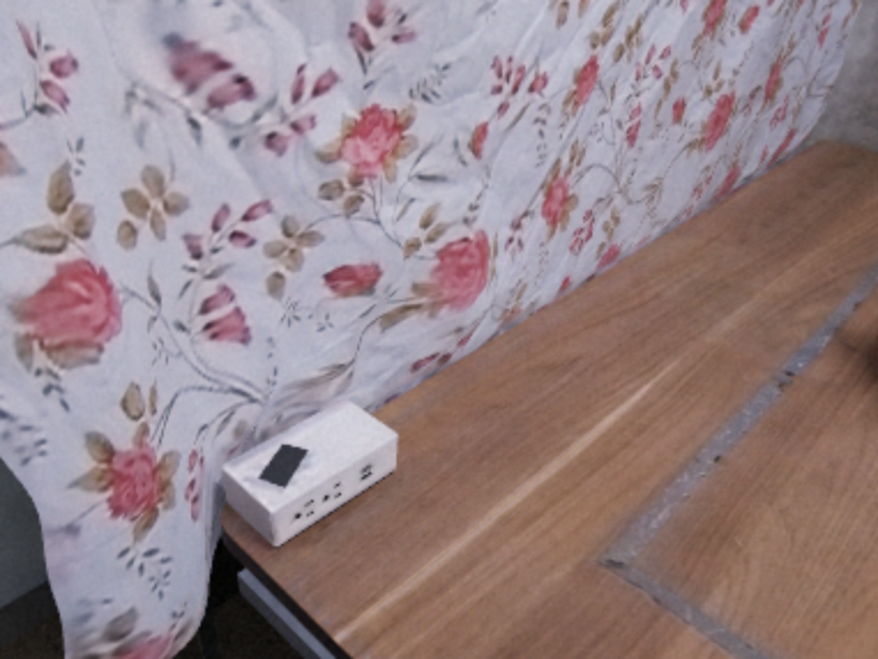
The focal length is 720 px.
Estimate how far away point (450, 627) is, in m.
0.540
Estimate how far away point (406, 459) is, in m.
0.677
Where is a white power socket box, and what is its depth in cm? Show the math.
Position in the image: (293, 461)
Opposite edges: (239, 513), (382, 421)
Span in the image = √((382 − 239)² + (513 − 421)²) = 170 px
True span ≈ 14.6 cm
Depth = focal length × true span ÷ span in the image = 720 × 14.6 ÷ 170 = 61.8 cm
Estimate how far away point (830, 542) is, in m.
0.623
